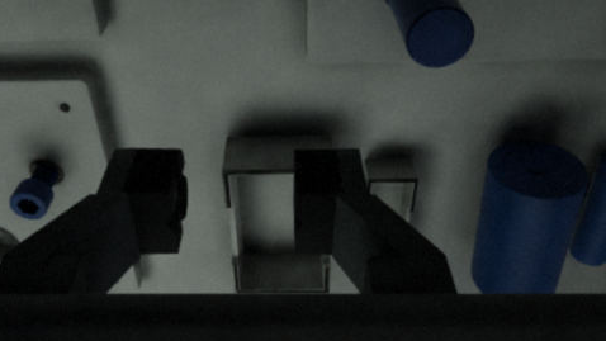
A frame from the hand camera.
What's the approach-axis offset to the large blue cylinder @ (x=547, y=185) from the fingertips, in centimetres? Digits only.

4.1

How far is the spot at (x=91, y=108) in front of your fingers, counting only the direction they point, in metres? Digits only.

0.059

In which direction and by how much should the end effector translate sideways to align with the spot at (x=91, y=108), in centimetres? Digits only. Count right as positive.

-5.6

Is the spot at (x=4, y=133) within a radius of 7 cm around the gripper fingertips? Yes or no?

no

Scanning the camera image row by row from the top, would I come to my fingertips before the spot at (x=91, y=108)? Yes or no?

no

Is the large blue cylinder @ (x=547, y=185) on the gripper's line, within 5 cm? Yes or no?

no

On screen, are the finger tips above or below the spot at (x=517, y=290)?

above

